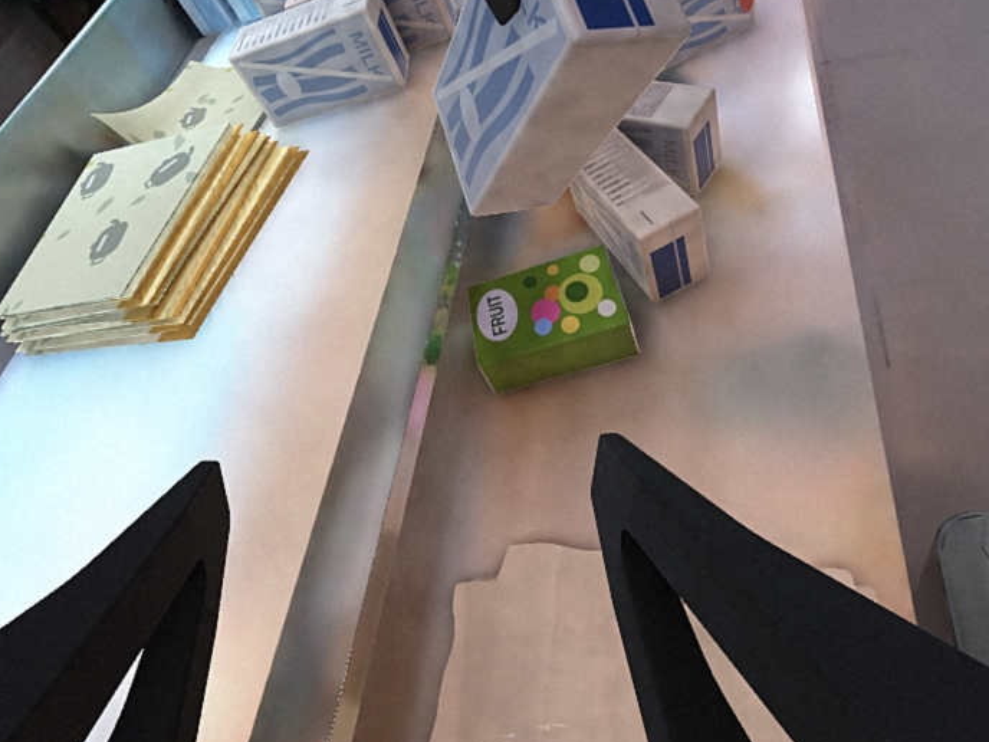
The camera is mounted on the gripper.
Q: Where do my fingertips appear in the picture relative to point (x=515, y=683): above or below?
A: above
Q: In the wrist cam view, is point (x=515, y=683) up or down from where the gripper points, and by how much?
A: down: 23.9 centimetres
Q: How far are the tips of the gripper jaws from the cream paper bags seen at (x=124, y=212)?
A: about 38.7 centimetres
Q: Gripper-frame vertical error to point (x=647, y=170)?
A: down: 6.2 centimetres
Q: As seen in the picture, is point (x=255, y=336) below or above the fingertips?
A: above
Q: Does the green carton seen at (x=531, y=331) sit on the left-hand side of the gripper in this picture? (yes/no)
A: no
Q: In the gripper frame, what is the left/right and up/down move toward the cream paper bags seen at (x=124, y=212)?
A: left: 17.5 centimetres, down: 9.6 centimetres
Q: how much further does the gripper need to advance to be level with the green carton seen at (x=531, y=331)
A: about 25.5 centimetres
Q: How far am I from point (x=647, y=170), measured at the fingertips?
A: about 34.6 centimetres
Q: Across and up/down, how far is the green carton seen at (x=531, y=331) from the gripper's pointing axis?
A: right: 7.9 centimetres, down: 14.4 centimetres
